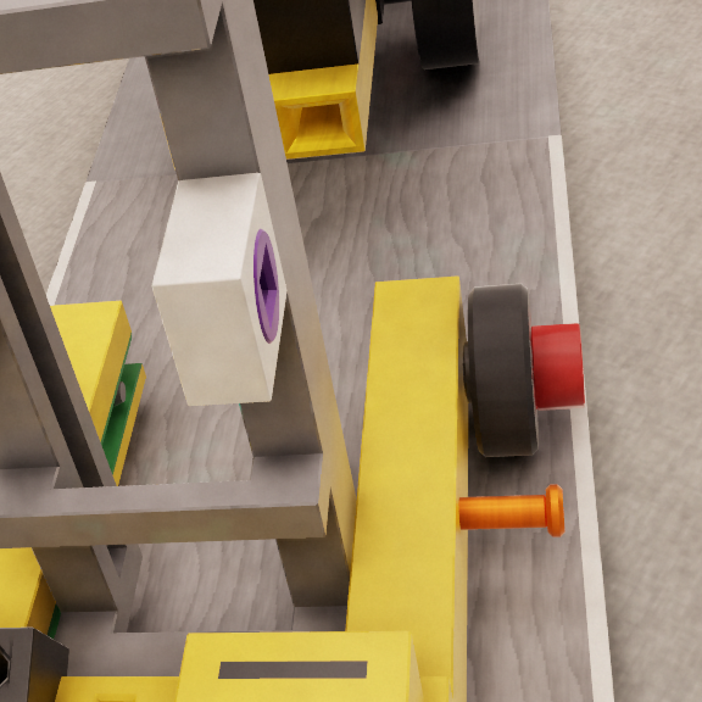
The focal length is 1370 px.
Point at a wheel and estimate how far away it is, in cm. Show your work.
Location: (527, 368)
Edge pixels: (517, 284), (528, 455)
Span in the image = sqrt((528 - 517)^2 + (455 - 284)^2) = 171 px
Real span: about 2.9 cm
Distance = focal length * real span / span in the image = 1370 * 2.9 / 171 = 23.2 cm
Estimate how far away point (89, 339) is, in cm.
25.2
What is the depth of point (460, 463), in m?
0.22
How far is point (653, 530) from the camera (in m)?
0.24
